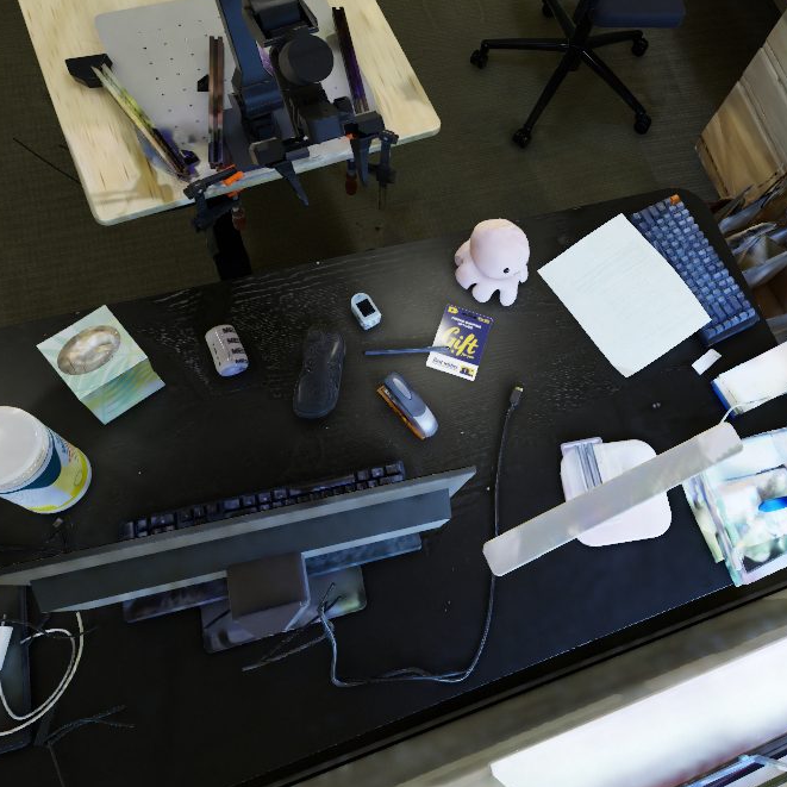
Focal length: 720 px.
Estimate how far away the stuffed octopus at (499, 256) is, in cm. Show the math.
Physical size ≈ 15.0 cm
Endpoints: (472, 293), (520, 230)
Size in the image = sqrt((520 - 472)^2 + (293 - 230)^2) = 79 px
Depth = focal length * physical size / size in the image = 720 * 15.0 / 79 = 136.7 cm
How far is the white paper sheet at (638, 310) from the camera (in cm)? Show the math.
Physical size ≈ 28.3 cm
Endpoints: (581, 239), (669, 349)
Size in the image = sqrt((669 - 581)^2 + (349 - 239)^2) = 141 px
Depth = focal length * physical size / size in the image = 720 * 28.3 / 141 = 144.5 cm
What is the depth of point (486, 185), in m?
2.382
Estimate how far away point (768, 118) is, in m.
2.187
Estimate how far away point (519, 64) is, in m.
2.616
